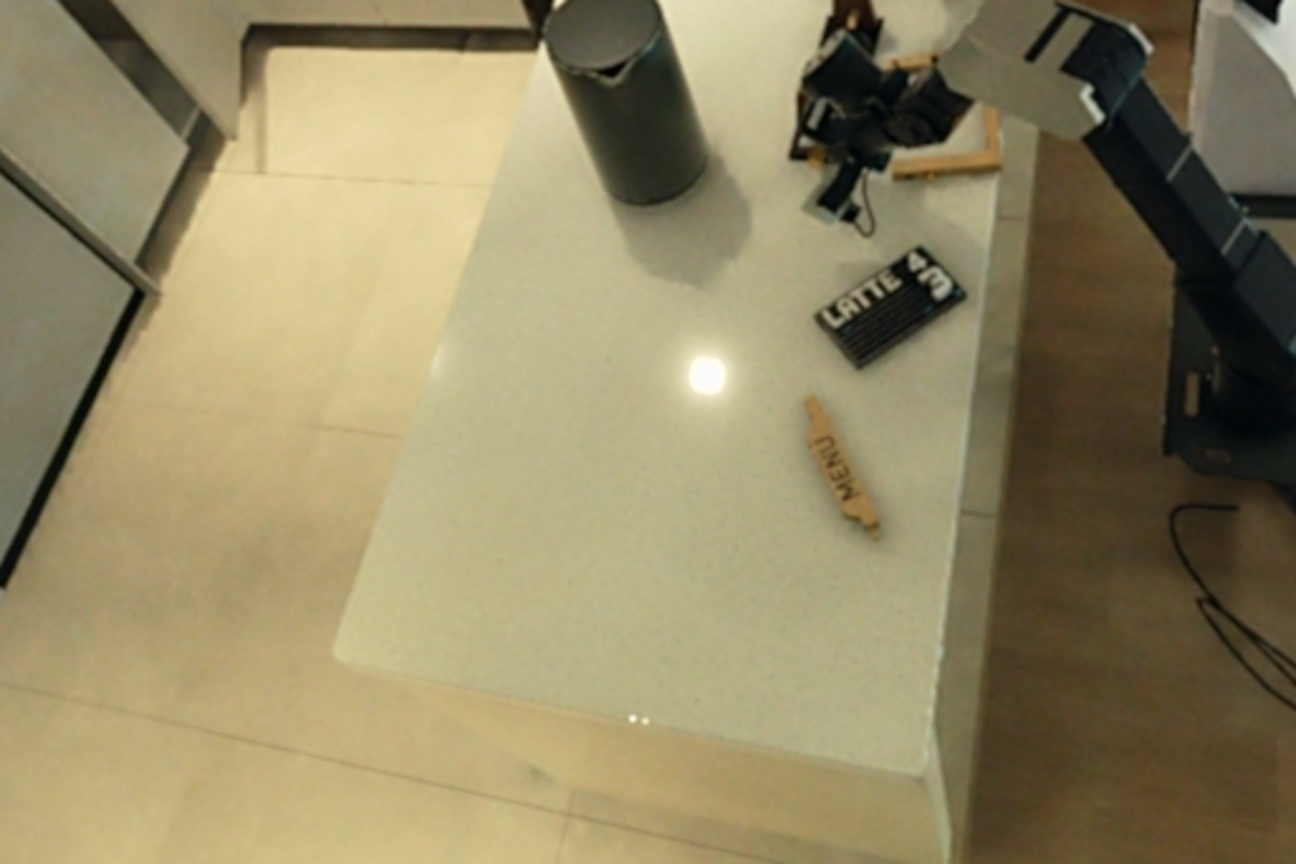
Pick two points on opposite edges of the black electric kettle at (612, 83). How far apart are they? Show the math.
Physical size ≈ 12.8 cm
Opposite edges: (566, 102), (679, 57)
Apparent size = √((679 - 566)² + (102 - 57)²) = 122 px
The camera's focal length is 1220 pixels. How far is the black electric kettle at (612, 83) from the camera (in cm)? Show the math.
Depth = focal length × physical size / apparent size = 1220 × 12.8 / 122 = 128.0 cm
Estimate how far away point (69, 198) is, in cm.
238.3
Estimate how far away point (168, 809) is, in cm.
205.6
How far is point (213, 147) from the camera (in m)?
2.823
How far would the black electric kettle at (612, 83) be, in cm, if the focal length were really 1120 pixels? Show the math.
Depth = focal length × physical size / apparent size = 1120 × 12.8 / 122 = 117.5 cm
